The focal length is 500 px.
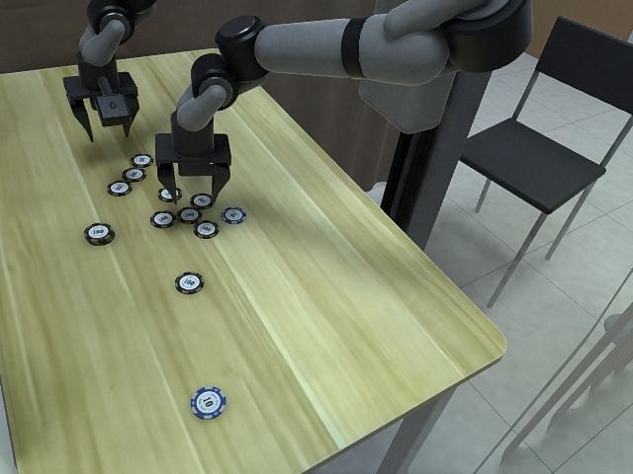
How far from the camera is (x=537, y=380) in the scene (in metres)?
1.541

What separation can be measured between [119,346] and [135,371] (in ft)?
0.147

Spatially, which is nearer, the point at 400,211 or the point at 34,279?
the point at 34,279

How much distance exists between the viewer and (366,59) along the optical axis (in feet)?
1.684

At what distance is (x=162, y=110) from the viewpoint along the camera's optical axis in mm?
1027

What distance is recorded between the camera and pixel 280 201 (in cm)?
85.8

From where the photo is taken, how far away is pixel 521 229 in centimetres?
208.0

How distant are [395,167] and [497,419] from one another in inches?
32.08

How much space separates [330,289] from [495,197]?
170.4cm

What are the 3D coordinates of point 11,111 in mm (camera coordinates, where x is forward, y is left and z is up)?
(958, 587, 243)

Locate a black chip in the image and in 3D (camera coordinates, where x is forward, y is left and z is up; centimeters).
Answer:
(100,235), at (73.5, 31.9, 0.2)

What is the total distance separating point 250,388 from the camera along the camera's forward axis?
1.956 ft

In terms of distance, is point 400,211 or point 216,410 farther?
point 400,211

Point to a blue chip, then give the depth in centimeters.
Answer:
(233,215), 81.2 centimeters

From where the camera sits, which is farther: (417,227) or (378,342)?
(417,227)

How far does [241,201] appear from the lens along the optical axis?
0.845 meters

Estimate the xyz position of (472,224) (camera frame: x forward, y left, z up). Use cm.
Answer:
(206.4, -64.5, 5.1)

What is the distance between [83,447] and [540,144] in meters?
1.625

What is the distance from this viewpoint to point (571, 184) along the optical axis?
152.9cm
